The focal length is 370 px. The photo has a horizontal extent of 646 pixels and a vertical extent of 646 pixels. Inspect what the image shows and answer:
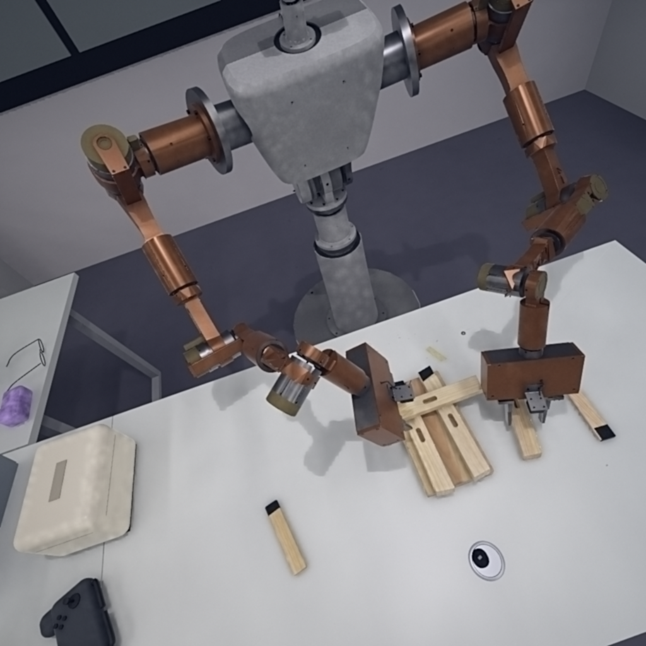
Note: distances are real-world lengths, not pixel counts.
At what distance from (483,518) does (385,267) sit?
161.3 centimetres

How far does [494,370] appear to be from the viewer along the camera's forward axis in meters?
0.644

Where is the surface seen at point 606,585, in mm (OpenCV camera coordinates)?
(452, 418, 583)

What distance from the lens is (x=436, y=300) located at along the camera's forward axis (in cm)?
190.8

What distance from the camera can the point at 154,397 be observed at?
1.916 meters

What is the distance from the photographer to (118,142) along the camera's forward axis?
25.25 inches

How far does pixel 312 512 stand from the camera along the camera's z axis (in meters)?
0.741

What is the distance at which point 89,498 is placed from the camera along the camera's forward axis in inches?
28.41

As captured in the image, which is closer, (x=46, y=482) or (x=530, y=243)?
(x=530, y=243)

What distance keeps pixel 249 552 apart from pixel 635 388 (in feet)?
2.768

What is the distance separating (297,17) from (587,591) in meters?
1.071

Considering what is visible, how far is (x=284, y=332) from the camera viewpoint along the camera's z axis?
79.11 inches

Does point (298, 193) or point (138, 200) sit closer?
point (138, 200)

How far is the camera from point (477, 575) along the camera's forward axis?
0.624 meters

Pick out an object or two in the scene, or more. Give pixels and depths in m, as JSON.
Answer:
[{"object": "wooden crossbar", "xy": [277, 513], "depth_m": 0.745}, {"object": "wooden leg", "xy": [475, 464], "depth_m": 0.682}, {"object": "case", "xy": [88, 480], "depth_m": 0.742}]

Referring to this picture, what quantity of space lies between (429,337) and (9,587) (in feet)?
3.585

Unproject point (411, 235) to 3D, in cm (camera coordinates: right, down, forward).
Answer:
(54.2, -53.4, 223.5)

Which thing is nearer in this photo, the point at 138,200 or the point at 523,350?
the point at 523,350
